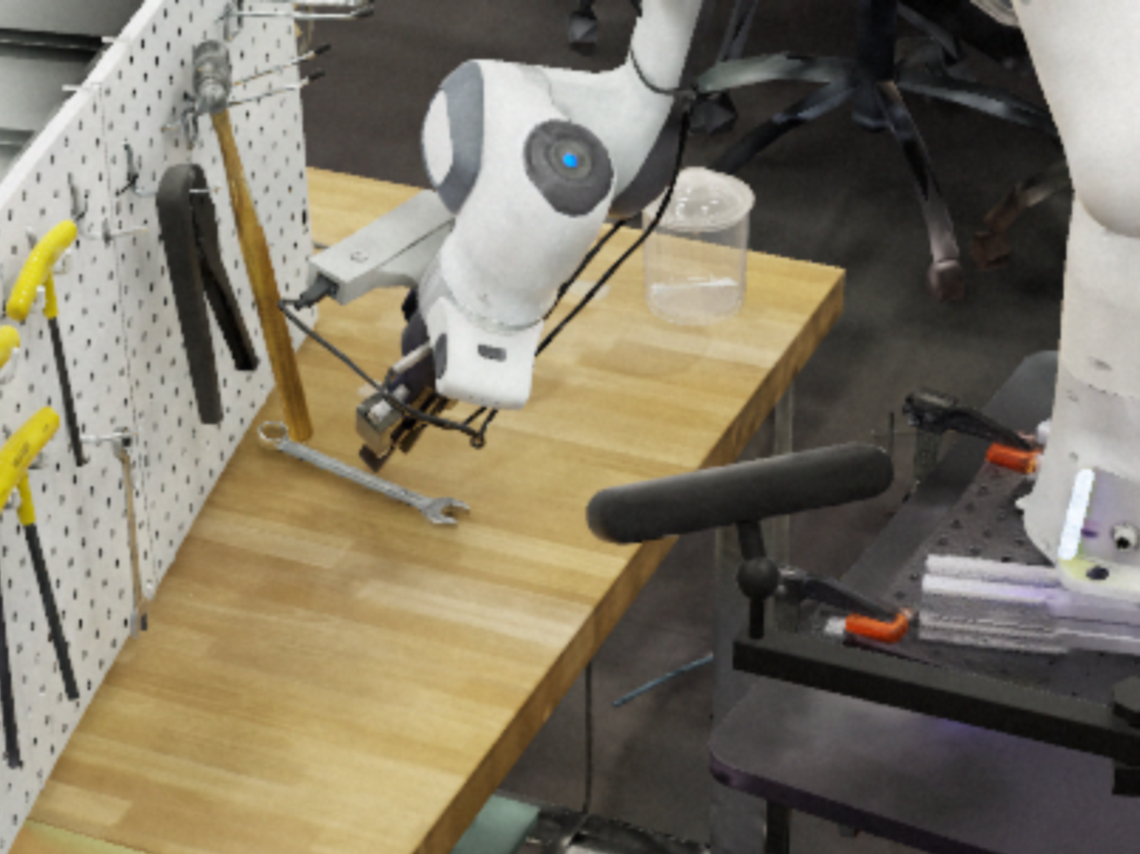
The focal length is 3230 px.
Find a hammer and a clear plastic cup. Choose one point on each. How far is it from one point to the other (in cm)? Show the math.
Hammer: pixel (207, 77), depth ≈ 226.6 cm
Clear plastic cup: pixel (705, 289), depth ≈ 263.5 cm
Offset in the image plane ≈ 39.8 cm
Depth offset = 263.5 − 226.6 = 36.9 cm
Straight-line distance = √(offset in the image plane² + depth offset²) = √(39.8² + 36.9²) = 54.3 cm
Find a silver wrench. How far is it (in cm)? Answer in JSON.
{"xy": [434, 518], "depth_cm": 241.8}
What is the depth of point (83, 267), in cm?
215.5
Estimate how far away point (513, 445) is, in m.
2.516
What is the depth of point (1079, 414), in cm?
219.7
